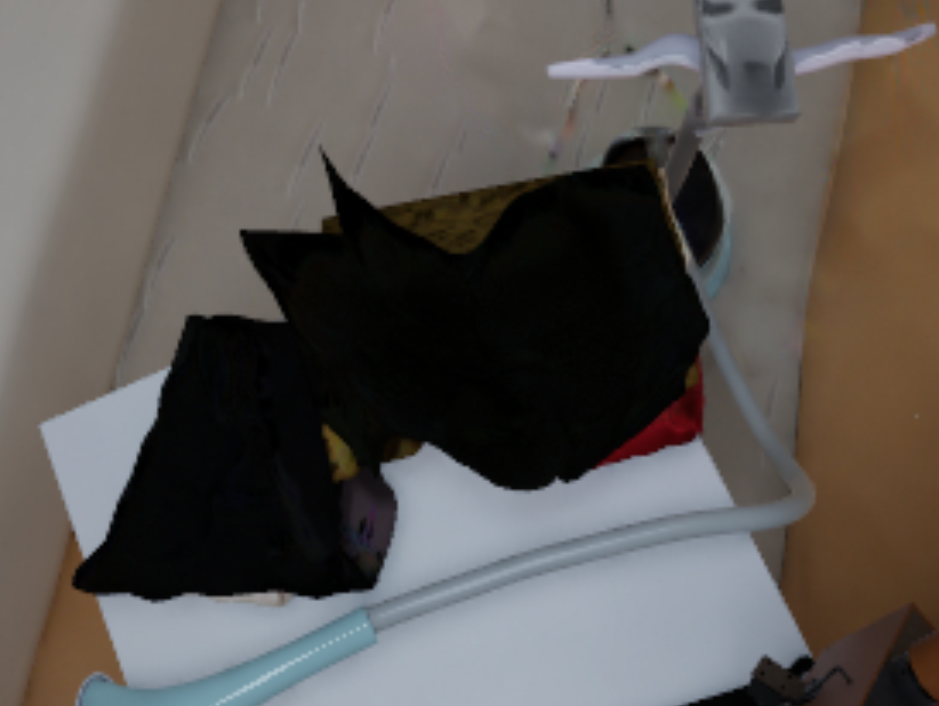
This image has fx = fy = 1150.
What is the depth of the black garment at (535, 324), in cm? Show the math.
Real size ≈ 37.3 cm
Opposite edges: (281, 311), (708, 334)
Size in the image = √((708 − 281)² + (334 − 311)²) = 428 px
Distance from the camera = focal length × real size ÷ size in the image = 1150 × 37.3 ÷ 428 = 100.2 cm
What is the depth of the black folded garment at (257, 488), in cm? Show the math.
Real size ≈ 25.6 cm
Opposite edges: (144, 439), (390, 546)
Size in the image = √((390 − 144)² + (546 − 439)²) = 268 px
Distance from the camera = focal length × real size ÷ size in the image = 1150 × 25.6 ÷ 268 = 109.9 cm
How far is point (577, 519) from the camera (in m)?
1.115
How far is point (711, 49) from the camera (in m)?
1.178
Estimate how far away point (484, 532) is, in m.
1.115
